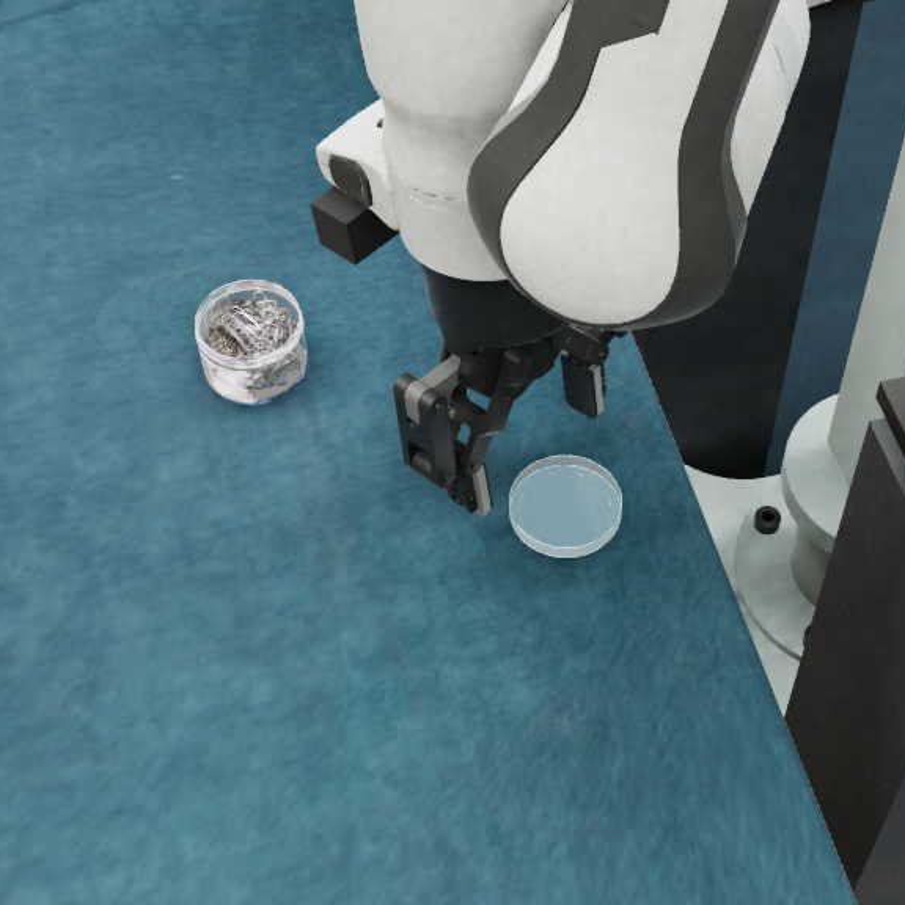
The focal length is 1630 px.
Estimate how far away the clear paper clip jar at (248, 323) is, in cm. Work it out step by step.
Real size ≈ 7.0 cm
Edges: (238, 281), (268, 402)
Apparent size = √((268 − 238)² + (402 − 281)²) = 125 px
Depth = focal length × real size ÷ apparent size = 1630 × 7.0 ÷ 125 = 91.3 cm
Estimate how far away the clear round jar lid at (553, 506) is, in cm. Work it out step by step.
Real size ≈ 6.0 cm
Edges: (509, 506), (622, 506)
Apparent size = 622 − 509 = 113 px
Depth = focal length × real size ÷ apparent size = 1630 × 6.0 ÷ 113 = 86.5 cm
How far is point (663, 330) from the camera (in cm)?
139.3
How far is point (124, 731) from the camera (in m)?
0.789
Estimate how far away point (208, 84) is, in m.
1.063
